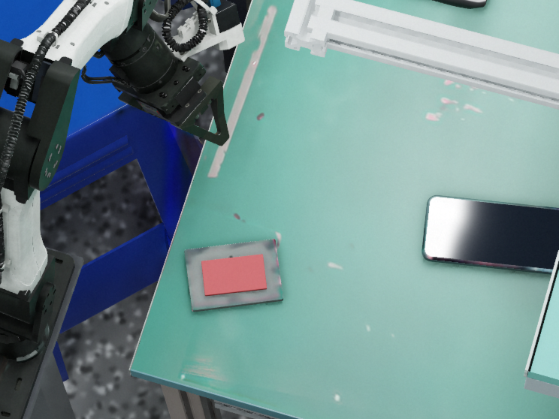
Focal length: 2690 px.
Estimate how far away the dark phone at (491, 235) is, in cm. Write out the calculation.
Real size ≈ 7.6 cm
Opposite edges: (488, 267), (495, 201)
Size in pixels = √((495 - 488)² + (267 - 201)²) = 66 px
Depth = focal length × real size / size in pixels = 2690 × 7.6 / 66 = 309.8 cm
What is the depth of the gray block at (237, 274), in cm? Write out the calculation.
Real size ≈ 10.0 cm
Opposite edges: (188, 280), (279, 269)
Size in pixels = √((279 - 188)² + (280 - 269)²) = 92 px
Depth = focal length × real size / size in pixels = 2690 × 10.0 / 92 = 292.4 cm
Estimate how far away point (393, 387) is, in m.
2.892
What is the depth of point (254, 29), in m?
3.054
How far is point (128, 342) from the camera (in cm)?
386.1
